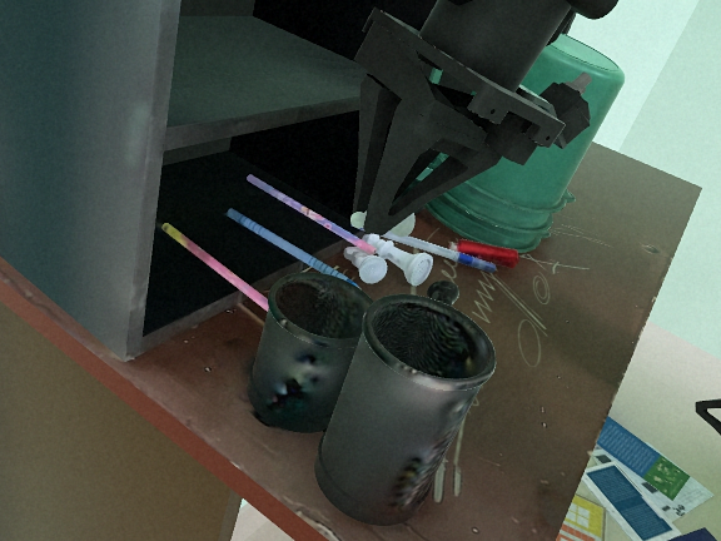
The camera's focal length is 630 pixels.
Depth estimate for the pink patterned pencil at pixel (172, 229), please.
18.0 in
The black pen holder at pixel (377, 366) or the blue leaflet at pixel (645, 517): which one is nearer the camera?
The black pen holder
What is the depth value of the spot at (401, 446)?
11.4 in
Along the viewing direction, how far away is the spot at (550, 154)?
22.6 in
The spot at (487, 83) is how far from the camera?
10.6 in
What's the depth of the spot at (264, 304) in this frame?
16.4 in
Camera distance of the spot at (297, 276)?
14.2 in
